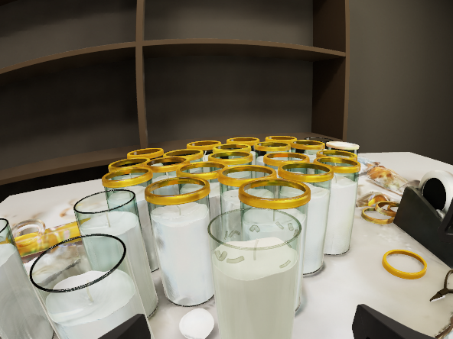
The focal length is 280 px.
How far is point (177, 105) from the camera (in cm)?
141.6
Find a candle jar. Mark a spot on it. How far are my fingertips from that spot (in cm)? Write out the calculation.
Where the fingertips would meet: pixel (250, 324), depth ≈ 10.8 cm
Candle jar: pixel (186, 203), depth ≈ 27.0 cm
Forward = object depth − fingertip depth = 27.0 − 10.8 = 16.2 cm
Right of the fingertips ≈ -7.1 cm
Down from the fingertips ≈ -5.5 cm
Distance = √(forward² + right² + down²) = √(16.2² + (-7.1)² + (-5.5)²) = 18.5 cm
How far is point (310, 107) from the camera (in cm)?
172.3
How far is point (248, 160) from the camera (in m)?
0.426
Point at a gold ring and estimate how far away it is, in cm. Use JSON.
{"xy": [389, 269], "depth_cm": 37.8}
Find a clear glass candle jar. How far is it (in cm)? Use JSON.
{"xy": [265, 256], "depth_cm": 17.6}
